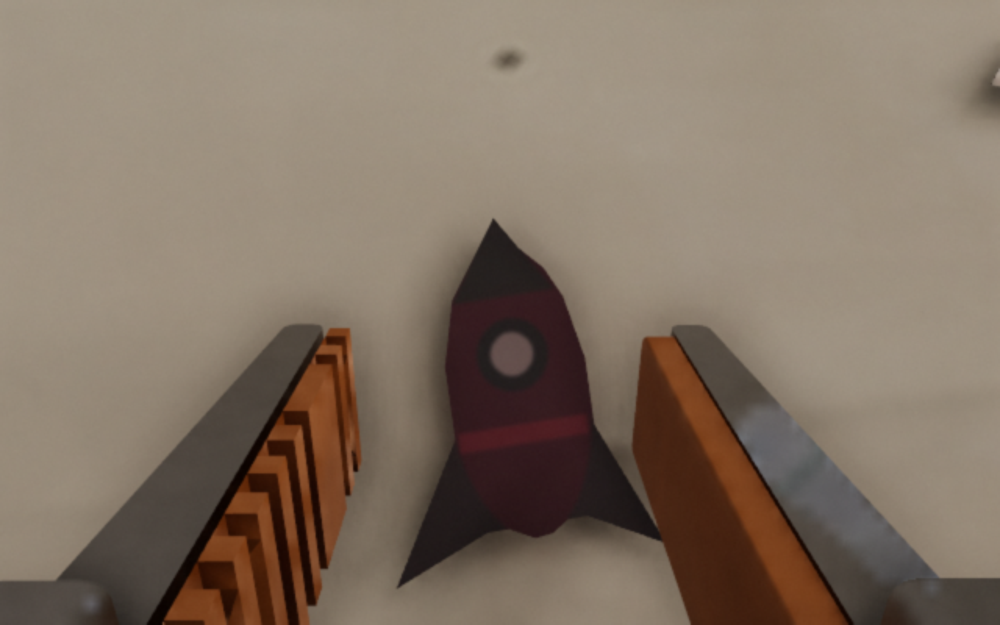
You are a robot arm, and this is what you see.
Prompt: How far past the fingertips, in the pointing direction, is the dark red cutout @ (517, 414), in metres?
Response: That'd be 0.011 metres.

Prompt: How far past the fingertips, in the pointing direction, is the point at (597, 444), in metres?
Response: That'd be 0.009 metres.

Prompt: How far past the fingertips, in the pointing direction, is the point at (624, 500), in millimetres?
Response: Approx. 5 millimetres.

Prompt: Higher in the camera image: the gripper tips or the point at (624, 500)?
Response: The gripper tips are higher in the camera image.

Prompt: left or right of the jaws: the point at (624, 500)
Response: Hmm, right.

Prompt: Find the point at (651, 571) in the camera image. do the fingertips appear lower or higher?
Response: In the camera image, the fingertips appear higher than the point at (651, 571).

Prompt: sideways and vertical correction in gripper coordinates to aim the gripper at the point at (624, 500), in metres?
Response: You'd move 0.016 metres to the right and 0.018 metres down.

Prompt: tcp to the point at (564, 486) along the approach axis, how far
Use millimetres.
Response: That'd be 6 millimetres.

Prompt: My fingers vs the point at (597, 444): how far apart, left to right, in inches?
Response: I'd say 0.5 inches to the right.

